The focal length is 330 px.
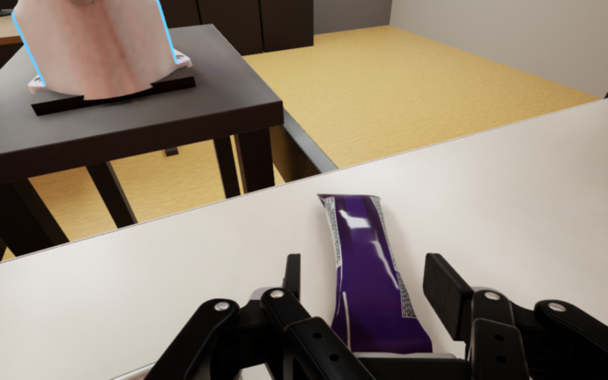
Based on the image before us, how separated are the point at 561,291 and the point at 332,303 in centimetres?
13.4

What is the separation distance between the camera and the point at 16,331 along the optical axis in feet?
0.595

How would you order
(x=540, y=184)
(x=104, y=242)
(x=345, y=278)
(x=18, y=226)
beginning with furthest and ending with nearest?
(x=18, y=226), (x=540, y=184), (x=104, y=242), (x=345, y=278)

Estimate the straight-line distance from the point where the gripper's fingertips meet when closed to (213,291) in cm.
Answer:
9.1

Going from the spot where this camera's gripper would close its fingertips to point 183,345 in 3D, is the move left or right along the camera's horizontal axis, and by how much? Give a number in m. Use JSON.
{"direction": "left", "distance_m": 0.062}

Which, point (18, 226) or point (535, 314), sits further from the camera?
point (18, 226)

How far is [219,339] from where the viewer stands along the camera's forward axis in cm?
10.1

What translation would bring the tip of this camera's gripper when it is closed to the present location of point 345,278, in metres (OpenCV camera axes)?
(-0.007, 0.007, 0.002)

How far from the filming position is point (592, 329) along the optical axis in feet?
0.327

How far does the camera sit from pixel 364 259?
17.7cm

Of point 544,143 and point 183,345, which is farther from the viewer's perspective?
point 544,143

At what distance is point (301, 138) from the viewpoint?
40.1 cm

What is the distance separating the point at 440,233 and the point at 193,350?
18.8cm

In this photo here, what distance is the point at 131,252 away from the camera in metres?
0.224

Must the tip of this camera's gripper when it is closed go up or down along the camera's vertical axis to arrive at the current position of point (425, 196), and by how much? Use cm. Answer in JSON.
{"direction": "up", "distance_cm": 3.4}

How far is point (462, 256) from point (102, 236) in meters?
0.247

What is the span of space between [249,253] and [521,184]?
0.736 feet

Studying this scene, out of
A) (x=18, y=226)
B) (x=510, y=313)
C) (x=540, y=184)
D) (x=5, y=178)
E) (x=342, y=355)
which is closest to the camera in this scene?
(x=342, y=355)

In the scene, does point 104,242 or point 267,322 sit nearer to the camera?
point 267,322

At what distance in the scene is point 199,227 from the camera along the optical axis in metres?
0.241

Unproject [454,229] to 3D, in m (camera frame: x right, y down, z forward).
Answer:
(0.106, 0.028, 0.234)

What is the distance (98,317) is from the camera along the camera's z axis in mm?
187

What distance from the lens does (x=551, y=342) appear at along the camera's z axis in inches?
4.23

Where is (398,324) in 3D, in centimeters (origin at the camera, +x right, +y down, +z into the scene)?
(4.5, 6.4, 15.8)

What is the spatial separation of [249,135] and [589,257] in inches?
13.15

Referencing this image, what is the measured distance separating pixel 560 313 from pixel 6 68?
684mm

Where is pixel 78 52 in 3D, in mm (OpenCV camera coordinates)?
(-235, -144, 346)
